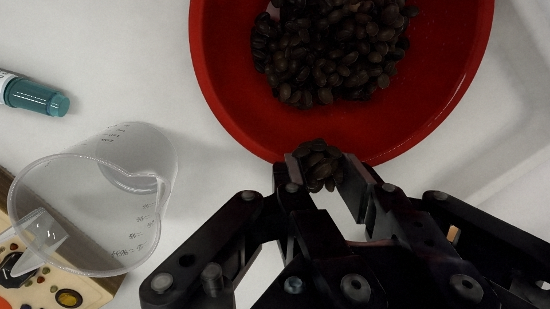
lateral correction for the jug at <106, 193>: left
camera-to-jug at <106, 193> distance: 0.243 m
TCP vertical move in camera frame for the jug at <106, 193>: down
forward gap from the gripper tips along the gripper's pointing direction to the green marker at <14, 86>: 0.059 m
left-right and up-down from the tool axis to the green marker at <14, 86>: left: 0.198 m, then up: 0.035 m
